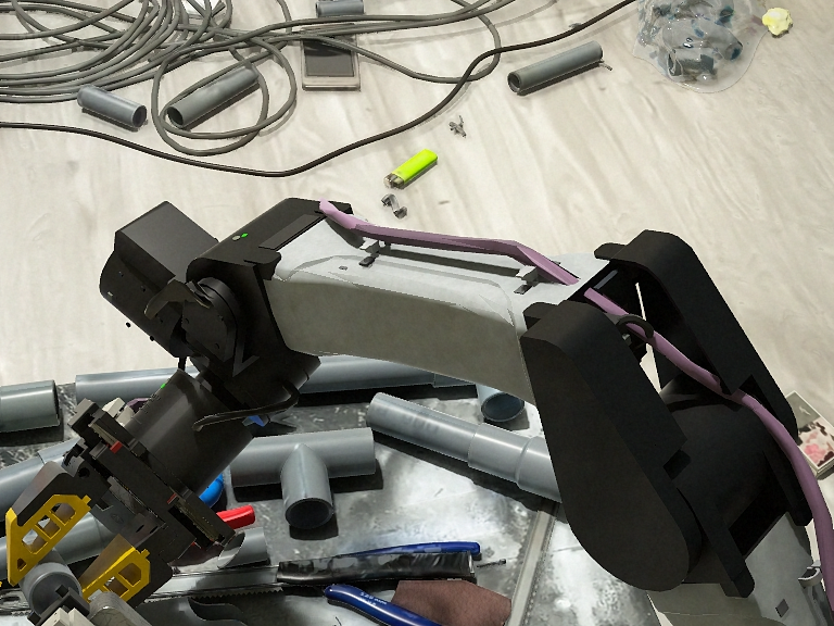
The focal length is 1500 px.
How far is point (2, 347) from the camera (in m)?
1.543
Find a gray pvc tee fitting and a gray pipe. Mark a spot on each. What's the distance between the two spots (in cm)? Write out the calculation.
Gray pvc tee fitting: pixel (305, 497), depth ≈ 101.6 cm
Gray pipe: pixel (402, 423), depth ≈ 108.1 cm
Offset across the image ≈ 7.9 cm
Depth offset = 108.1 - 101.6 = 6.5 cm
Straight-line distance = √(offset across the image² + depth offset²) = √(7.9² + 6.5²) = 10.2 cm
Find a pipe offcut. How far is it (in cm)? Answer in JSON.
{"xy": [528, 76], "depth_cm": 190.0}
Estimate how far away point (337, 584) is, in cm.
100.6
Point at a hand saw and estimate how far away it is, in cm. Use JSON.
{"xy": [418, 566], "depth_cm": 100.3}
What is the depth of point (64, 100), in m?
1.855
